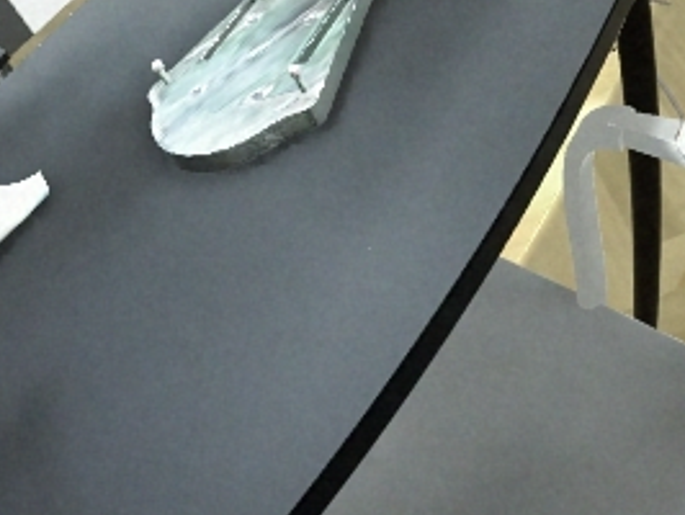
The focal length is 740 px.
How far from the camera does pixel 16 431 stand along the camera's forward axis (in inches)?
18.75

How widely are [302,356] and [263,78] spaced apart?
0.265 m

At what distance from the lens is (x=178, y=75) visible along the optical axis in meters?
0.652

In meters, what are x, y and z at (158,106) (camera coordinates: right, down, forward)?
(-0.163, -0.134, 0.631)

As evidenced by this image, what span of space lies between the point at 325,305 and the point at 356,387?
0.214ft

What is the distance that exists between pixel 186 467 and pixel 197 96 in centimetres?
33.5

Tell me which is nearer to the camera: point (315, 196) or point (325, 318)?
point (325, 318)

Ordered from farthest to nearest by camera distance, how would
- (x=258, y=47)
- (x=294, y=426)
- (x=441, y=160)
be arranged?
(x=258, y=47) > (x=441, y=160) > (x=294, y=426)

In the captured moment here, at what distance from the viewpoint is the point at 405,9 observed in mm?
629

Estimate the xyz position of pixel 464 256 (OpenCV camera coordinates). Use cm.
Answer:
(7.5, 0.0, 44.8)

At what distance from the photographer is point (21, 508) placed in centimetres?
43.3

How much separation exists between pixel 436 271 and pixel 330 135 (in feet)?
0.540

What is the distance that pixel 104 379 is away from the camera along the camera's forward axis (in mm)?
482

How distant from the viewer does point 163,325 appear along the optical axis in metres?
0.496

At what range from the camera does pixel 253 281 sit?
0.494m

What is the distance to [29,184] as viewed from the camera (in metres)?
0.654

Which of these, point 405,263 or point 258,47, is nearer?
point 405,263

